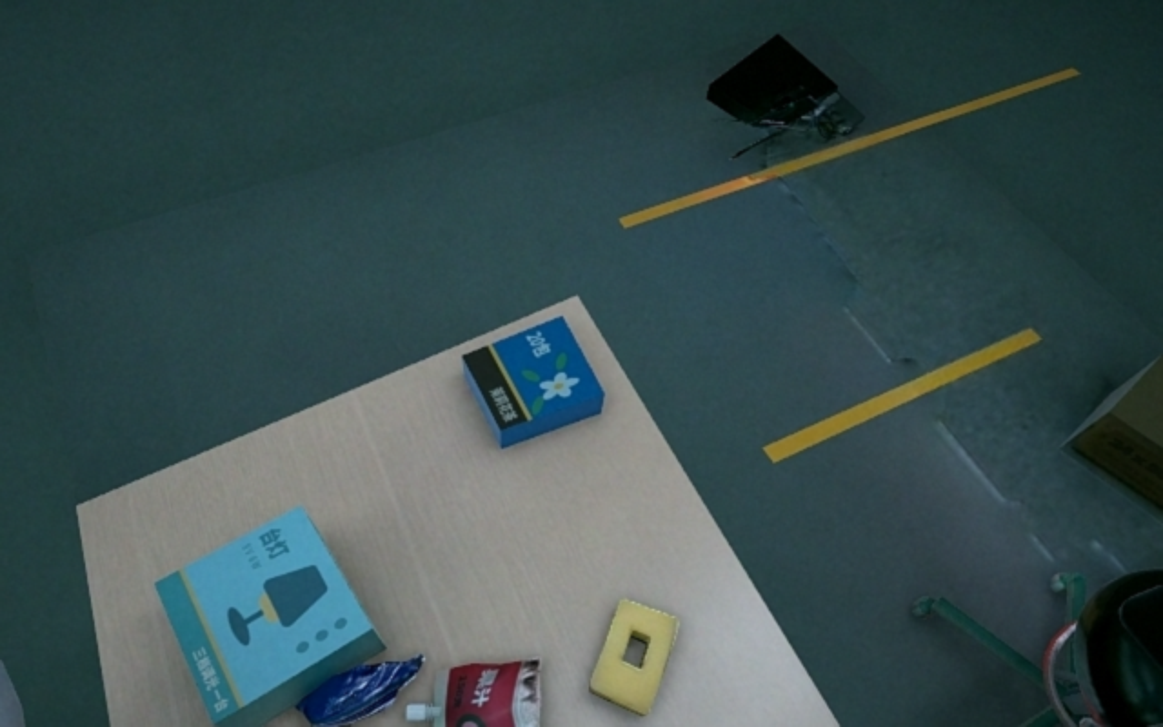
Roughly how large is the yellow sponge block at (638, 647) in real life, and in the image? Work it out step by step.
True size ≈ 10.1 cm
Opposite edges: (616, 705), (653, 609)
Apparent size = √((653 − 616)² + (705 − 609)²) = 103 px
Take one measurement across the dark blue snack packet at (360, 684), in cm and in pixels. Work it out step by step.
True size ≈ 4.8 cm
Opposite edges: (354, 667), (372, 713)
Apparent size = √((372 − 354)² + (713 − 667)²) = 49 px
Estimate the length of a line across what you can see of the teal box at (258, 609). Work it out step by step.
True size ≈ 16.6 cm
Opposite edges: (224, 545), (305, 695)
Apparent size = √((305 − 224)² + (695 − 545)²) = 170 px
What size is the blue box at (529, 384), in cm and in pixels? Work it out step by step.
True size ≈ 14.6 cm
Opposite edges: (478, 405), (588, 361)
Apparent size = √((588 − 478)² + (405 − 361)²) = 118 px
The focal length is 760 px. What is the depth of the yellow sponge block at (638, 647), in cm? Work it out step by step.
Depth = focal length × true size / apparent size = 760 × 10.1 / 103 = 74.5 cm
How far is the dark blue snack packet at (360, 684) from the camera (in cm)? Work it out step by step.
Depth = focal length × true size / apparent size = 760 × 4.8 / 49 = 74.4 cm
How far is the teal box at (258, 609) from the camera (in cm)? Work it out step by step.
Depth = focal length × true size / apparent size = 760 × 16.6 / 170 = 74.2 cm
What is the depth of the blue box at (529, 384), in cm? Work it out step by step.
Depth = focal length × true size / apparent size = 760 × 14.6 / 118 = 94.0 cm
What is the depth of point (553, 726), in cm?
76.4
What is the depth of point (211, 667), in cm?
68.7
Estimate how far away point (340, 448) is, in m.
0.91
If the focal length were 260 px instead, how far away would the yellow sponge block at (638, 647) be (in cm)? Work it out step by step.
Depth = focal length × true size / apparent size = 260 × 10.1 / 103 = 25.5 cm
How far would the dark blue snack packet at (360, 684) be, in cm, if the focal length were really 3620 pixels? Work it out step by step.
Depth = focal length × true size / apparent size = 3620 × 4.8 / 49 = 354.6 cm
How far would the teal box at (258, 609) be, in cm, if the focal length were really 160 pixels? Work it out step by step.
Depth = focal length × true size / apparent size = 160 × 16.6 / 170 = 15.6 cm
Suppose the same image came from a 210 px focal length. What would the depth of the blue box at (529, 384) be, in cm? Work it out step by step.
Depth = focal length × true size / apparent size = 210 × 14.6 / 118 = 26.0 cm
